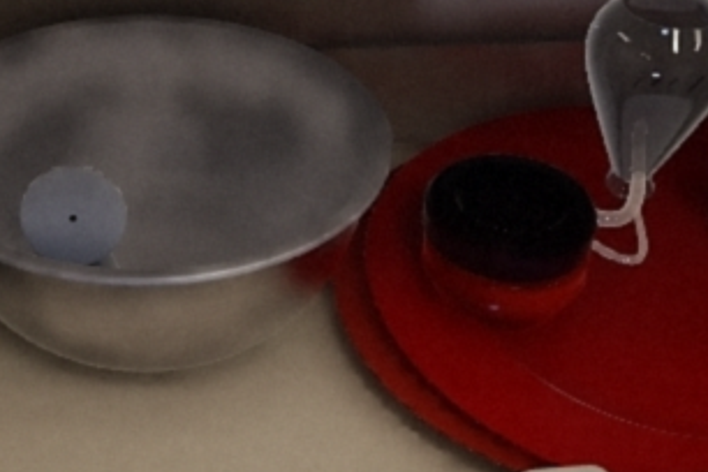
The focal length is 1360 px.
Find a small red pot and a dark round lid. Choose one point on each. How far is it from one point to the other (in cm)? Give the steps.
Small red pot: at (521, 304), depth ≈ 50.9 cm
Dark round lid: at (487, 202), depth ≈ 52.9 cm
Difference in the image plane ≈ 4.0 cm
Depth difference = 52.9 − 50.9 = 2.0 cm
Total distance = √(difference in the image plane² + depth difference²) = √(4.0² + 2.0²) = 4.5 cm
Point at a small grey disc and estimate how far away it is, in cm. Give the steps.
Position in the image: (84, 232)
Edges: (20, 206), (126, 221)
Span in the image = √((126 − 20)² + (221 − 206)²) = 107 px
Actual span ≈ 3.6 cm
Distance = focal length × actual span / span in the image = 1360 × 3.6 / 107 = 45.8 cm
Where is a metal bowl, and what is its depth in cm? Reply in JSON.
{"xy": [295, 149], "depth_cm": 57.7}
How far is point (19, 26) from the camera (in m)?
0.589
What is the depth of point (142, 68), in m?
0.587
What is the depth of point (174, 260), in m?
0.565
